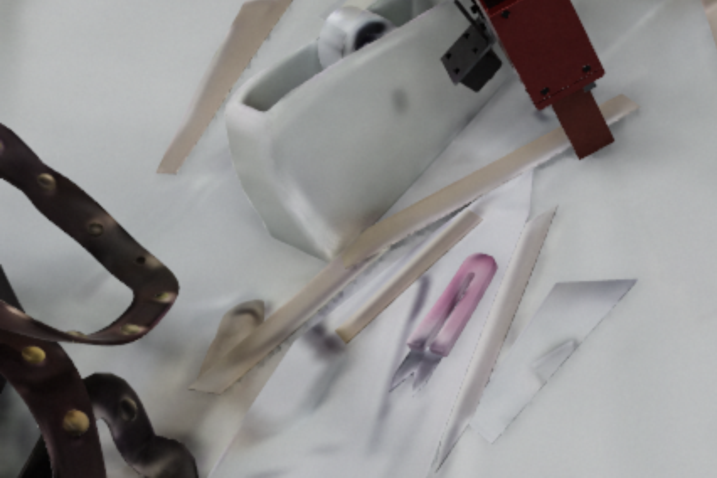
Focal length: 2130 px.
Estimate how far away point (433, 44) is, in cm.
129.0
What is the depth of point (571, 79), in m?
1.158
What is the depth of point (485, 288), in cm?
119.7
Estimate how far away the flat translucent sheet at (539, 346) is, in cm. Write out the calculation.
Physical span ≈ 10.8 cm
Endpoints: (469, 425), (597, 281)
Span in pixels = √((597 − 469)² + (425 − 281)²) = 193 px
Distance from the camera = focal length × physical span / span in pixels = 2130 × 10.8 / 193 = 119.2 cm
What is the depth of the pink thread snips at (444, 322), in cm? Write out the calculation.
Physical span ≈ 9.0 cm
Endpoints: (401, 383), (492, 256)
Span in pixels = √((492 − 401)² + (383 − 256)²) = 156 px
Distance from the camera = focal length × physical span / span in pixels = 2130 × 9.0 / 156 = 122.9 cm
